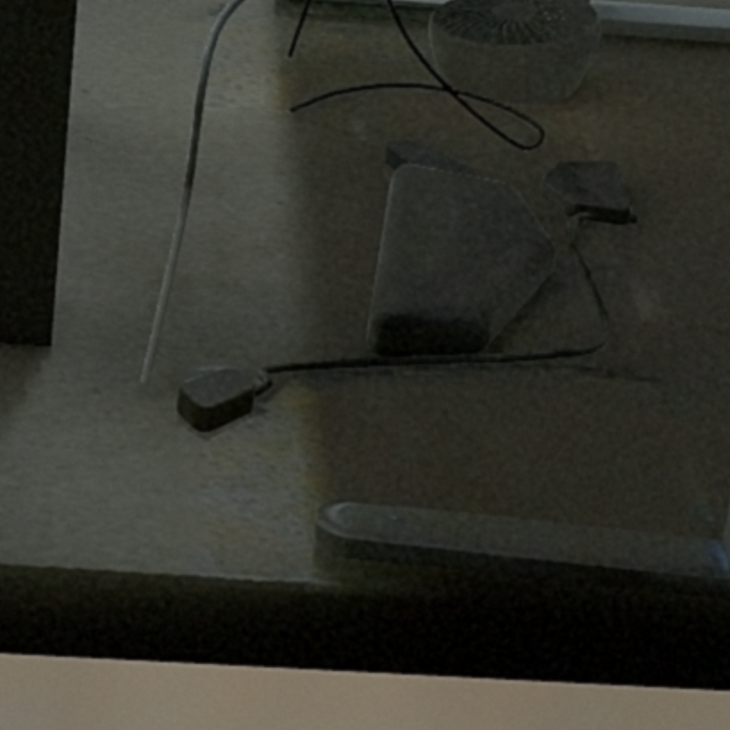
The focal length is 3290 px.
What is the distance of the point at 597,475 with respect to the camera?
10.021 feet

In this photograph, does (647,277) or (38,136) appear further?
(647,277)

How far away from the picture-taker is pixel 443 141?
3783 millimetres

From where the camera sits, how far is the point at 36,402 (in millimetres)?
3067

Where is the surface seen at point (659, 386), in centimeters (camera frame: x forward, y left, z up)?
(324.6, -29.1, -2.1)

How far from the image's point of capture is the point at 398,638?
9.002ft

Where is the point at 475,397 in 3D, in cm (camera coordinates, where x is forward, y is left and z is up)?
(317.9, -10.7, -3.1)

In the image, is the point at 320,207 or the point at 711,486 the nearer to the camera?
the point at 711,486

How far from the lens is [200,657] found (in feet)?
8.796

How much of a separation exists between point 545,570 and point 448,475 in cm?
22.0

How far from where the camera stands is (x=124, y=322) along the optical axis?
324.7cm

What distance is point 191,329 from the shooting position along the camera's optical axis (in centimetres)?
324.9

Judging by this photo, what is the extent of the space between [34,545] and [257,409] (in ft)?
1.161

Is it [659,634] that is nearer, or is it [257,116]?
[659,634]

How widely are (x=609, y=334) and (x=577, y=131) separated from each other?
0.588 meters

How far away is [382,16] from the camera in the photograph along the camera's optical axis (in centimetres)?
410.7

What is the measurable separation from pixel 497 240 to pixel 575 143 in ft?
1.484

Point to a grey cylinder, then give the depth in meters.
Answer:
(486, 27), 3.910 meters
